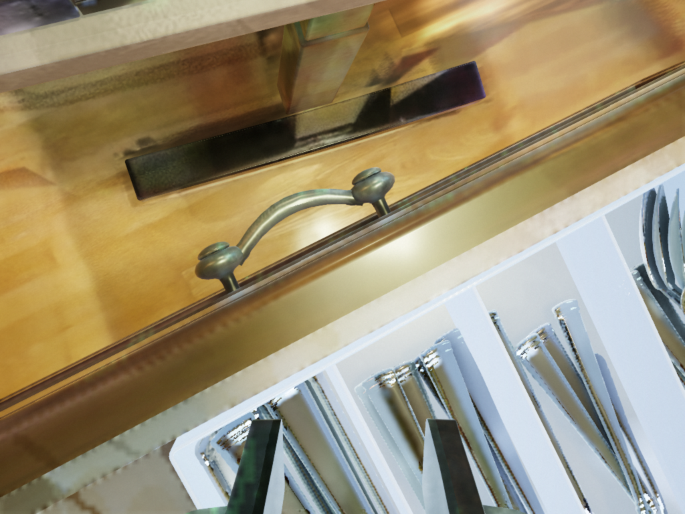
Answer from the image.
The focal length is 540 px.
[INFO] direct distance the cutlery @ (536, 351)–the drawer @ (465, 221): 14.1 centimetres.
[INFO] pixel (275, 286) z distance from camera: 16.2 centimetres.
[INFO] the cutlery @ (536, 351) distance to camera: 28.2 centimetres.
